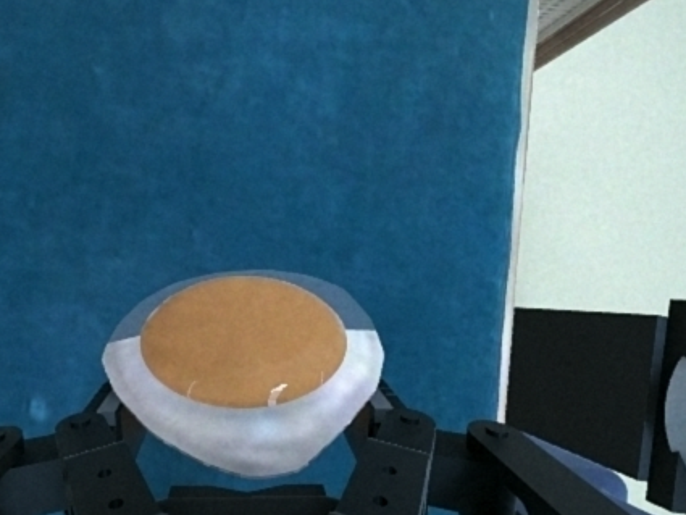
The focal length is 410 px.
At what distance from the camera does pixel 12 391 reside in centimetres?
21.9

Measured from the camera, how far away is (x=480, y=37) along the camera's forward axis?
1.237 feet

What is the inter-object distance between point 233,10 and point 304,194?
14.6 cm

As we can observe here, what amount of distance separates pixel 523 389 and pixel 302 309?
0.46 meters

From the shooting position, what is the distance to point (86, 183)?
24.9cm

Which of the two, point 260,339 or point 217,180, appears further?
point 217,180

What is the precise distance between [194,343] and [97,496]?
5.7 cm

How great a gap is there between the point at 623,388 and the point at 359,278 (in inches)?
10.79

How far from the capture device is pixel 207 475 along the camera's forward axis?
0.27m

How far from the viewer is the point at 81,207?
0.25m

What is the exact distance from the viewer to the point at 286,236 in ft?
0.99

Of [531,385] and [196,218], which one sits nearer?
[196,218]

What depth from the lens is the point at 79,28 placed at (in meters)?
0.26

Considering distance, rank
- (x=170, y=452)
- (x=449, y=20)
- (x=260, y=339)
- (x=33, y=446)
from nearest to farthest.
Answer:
(x=33, y=446)
(x=260, y=339)
(x=170, y=452)
(x=449, y=20)

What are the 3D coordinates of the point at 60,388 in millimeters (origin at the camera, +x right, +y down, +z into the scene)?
(-193, 89, 232)

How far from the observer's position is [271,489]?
7.8 centimetres

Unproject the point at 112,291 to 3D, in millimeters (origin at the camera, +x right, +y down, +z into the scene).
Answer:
(-162, 23, 250)

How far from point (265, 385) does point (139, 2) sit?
30.2cm

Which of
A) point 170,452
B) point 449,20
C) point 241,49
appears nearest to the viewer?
point 170,452

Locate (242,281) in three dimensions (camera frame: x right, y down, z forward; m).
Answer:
(-0.040, 0.009, 0.147)

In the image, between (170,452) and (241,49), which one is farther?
(241,49)

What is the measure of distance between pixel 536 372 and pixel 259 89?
1.394ft

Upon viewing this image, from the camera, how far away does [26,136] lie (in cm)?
23.6
